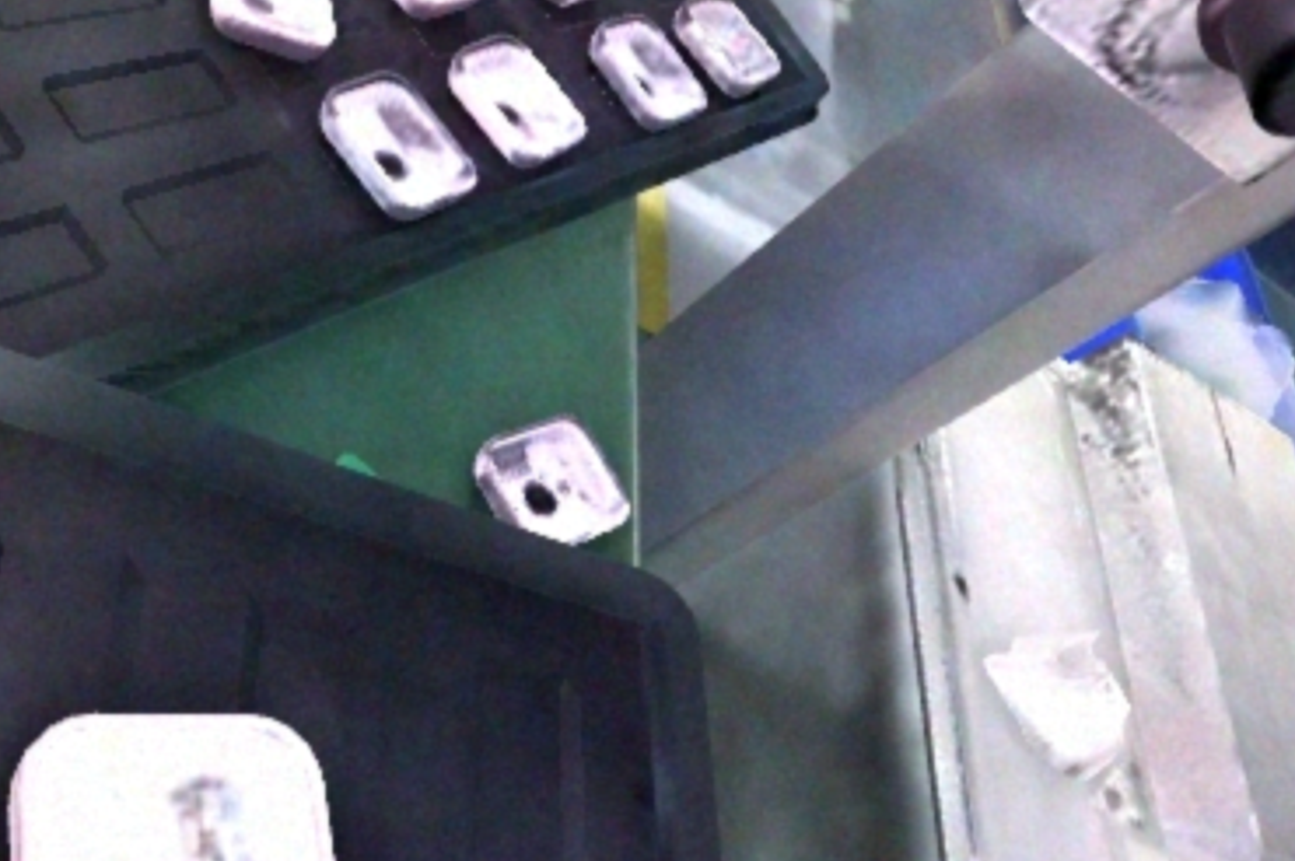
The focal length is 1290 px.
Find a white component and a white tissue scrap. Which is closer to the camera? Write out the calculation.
White component: at (127, 827), depth: about 14.8 cm
White tissue scrap: at (1041, 680), depth: about 42.0 cm
Comparison: 14.8 < 42.0
Answer: white component
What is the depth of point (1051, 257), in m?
0.378
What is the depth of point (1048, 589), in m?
0.468
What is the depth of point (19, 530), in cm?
15.9
